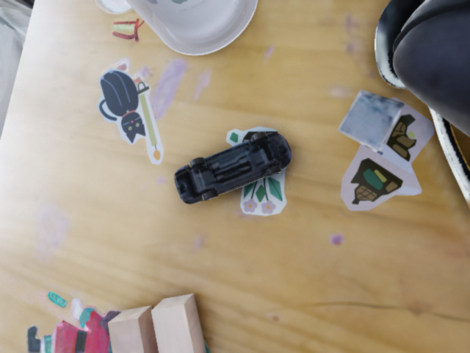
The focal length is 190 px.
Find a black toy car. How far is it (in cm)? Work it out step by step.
Location: (227, 170)
Opposite edges: (177, 190), (288, 144)
Span in pixels = sqrt((288 - 177)^2 + (190 - 144)^2) = 120 px
Actual span: about 7.4 cm
Depth = focal length * actual span / span in pixels = 190 * 7.4 / 120 = 11.7 cm
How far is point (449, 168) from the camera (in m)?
0.111
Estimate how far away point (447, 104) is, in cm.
7.6
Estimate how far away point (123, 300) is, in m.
0.148
